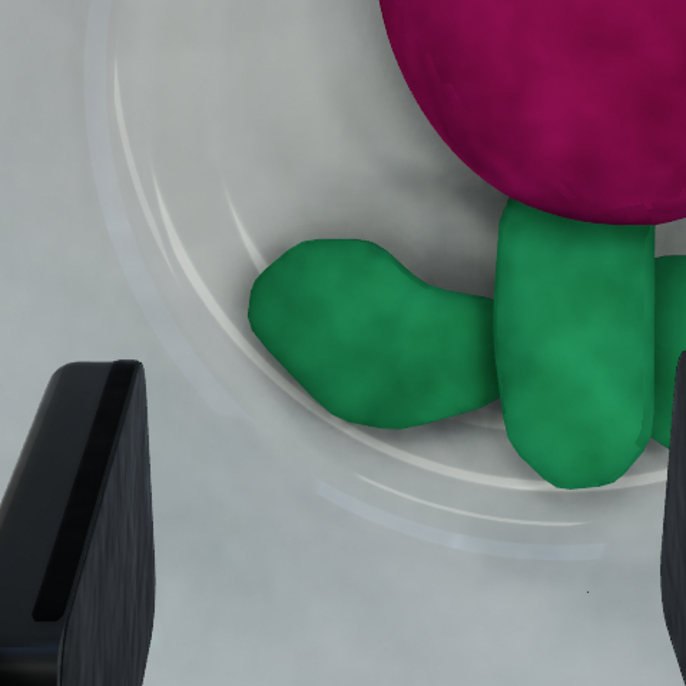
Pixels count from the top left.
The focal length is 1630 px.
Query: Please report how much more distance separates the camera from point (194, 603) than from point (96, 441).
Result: 10.8 centimetres
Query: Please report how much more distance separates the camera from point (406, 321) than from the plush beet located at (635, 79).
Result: 3.2 centimetres
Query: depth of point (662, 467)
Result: 24.2 centimetres
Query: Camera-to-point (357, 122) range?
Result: 23.8 centimetres
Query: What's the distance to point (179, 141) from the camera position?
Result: 23.6 centimetres
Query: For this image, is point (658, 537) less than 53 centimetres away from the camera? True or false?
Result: True
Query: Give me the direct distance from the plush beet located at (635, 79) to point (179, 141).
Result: 7.2 centimetres
